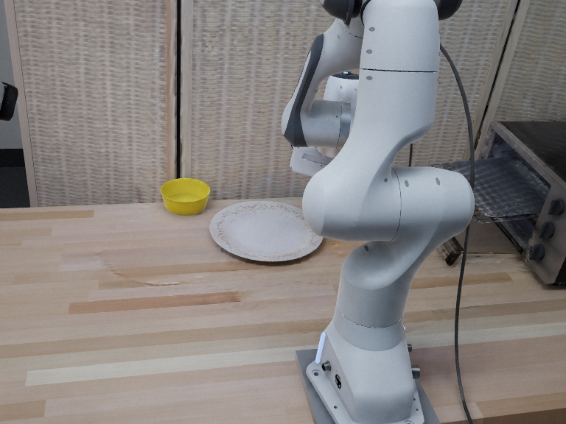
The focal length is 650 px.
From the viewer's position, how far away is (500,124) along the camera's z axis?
1.61 m

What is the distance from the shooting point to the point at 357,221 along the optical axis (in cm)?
90.3

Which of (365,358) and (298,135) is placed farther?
(298,135)

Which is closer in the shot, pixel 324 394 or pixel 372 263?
pixel 372 263

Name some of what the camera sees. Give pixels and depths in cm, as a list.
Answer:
- yellow bowl [185,189]: 163.9 cm
- white plate [278,224]: 155.9 cm

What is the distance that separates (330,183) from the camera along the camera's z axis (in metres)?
0.90

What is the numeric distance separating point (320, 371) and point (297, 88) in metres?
0.53

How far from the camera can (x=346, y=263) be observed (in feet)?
3.34

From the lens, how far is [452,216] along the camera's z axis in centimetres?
92.5

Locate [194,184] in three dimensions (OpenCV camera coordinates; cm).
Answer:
(-22.4, -7.0, 163.3)

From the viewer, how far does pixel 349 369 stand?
1016 millimetres

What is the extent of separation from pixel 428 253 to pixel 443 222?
6.0 centimetres

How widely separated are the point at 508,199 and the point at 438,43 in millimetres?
731

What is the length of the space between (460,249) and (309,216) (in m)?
0.65

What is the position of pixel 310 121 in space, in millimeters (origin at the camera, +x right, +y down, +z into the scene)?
(54, -176, 1262)

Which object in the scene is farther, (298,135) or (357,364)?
(298,135)

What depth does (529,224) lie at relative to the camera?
1.59 meters

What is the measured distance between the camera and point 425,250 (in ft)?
3.11
